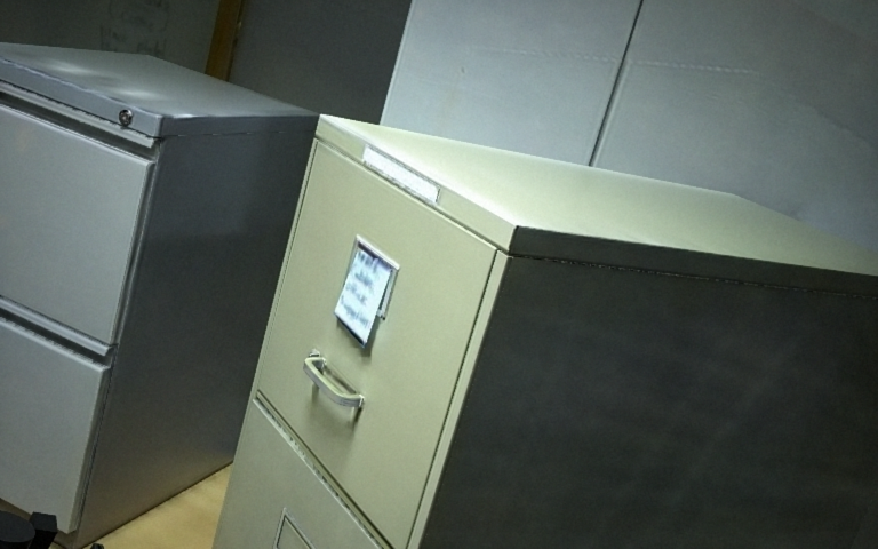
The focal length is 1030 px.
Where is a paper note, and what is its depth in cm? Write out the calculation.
Location: (368, 271)
Edge pixels: (348, 331), (374, 258)
Span in pixels = √((374 - 348)² + (331 - 258)²) = 77 px
Real span ≈ 7.8 cm
Distance = focal length × real span / span in pixels = 1030 × 7.8 / 77 = 104.3 cm
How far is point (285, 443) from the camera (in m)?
1.139
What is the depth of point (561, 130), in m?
1.680
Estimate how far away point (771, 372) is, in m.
1.112
